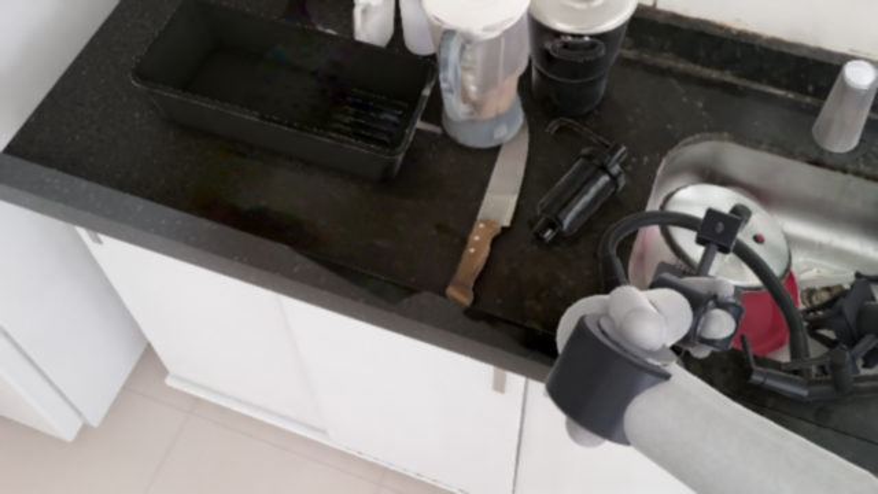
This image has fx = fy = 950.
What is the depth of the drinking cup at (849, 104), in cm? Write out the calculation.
Real span ≈ 13.0 cm
Edge pixels: (828, 149), (870, 64)
Span in pixels = √((870 - 828)² + (149 - 64)²) = 95 px
Depth = focal length × real span / span in pixels = 950 × 13.0 / 95 = 130.0 cm
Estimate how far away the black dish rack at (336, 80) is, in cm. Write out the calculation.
Real span ≈ 39.2 cm
Edge pixels: (148, 45), (416, 124)
Span in pixels = √((416 - 148)² + (124 - 45)²) = 279 px
Depth = focal length × real span / span in pixels = 950 × 39.2 / 279 = 133.5 cm
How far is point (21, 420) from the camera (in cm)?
198.7
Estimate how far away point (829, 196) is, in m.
1.345
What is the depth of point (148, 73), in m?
1.321
